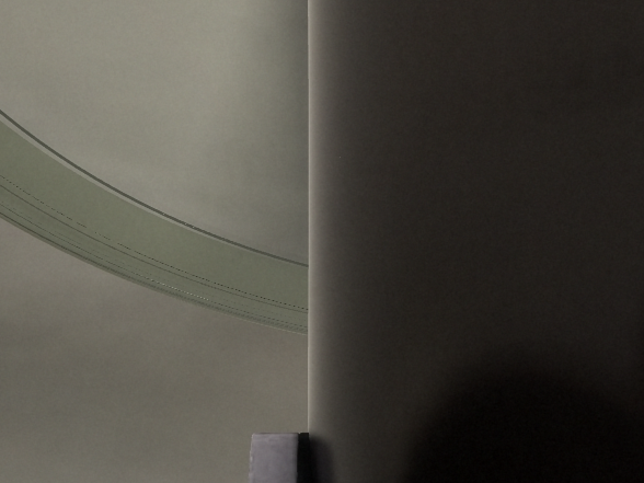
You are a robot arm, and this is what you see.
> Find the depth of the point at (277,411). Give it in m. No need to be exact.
Somewhere near 0.35 meters.
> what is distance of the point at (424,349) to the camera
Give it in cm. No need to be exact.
Roughly 11 centimeters.
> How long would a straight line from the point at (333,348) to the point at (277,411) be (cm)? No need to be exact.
About 22 centimeters, straight-line.
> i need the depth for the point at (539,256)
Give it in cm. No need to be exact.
11 centimeters.
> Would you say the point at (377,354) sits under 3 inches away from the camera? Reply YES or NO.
NO
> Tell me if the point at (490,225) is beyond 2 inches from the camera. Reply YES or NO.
YES
